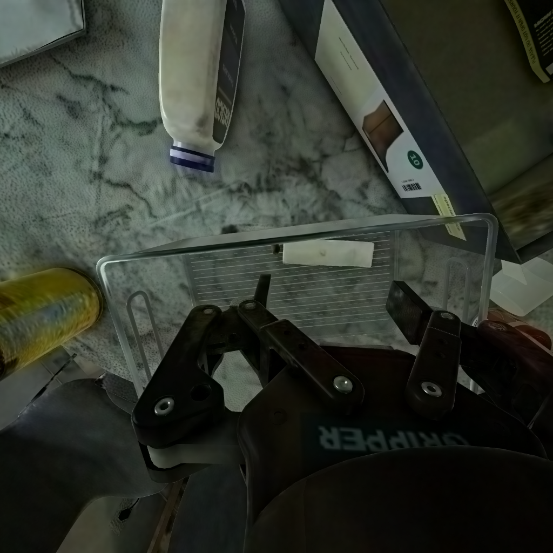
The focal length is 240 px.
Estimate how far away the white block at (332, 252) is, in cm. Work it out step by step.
Real span ≈ 9.5 cm
Opposite edges: (283, 250), (373, 254)
Span in pixels = √((373 − 283)² + (254 − 250)²) = 90 px
Distance from the camera = focal length × real span ÷ span in pixels = 240 × 9.5 ÷ 90 = 25.3 cm
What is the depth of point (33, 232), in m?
0.281
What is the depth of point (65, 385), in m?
0.680
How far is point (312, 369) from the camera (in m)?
0.074
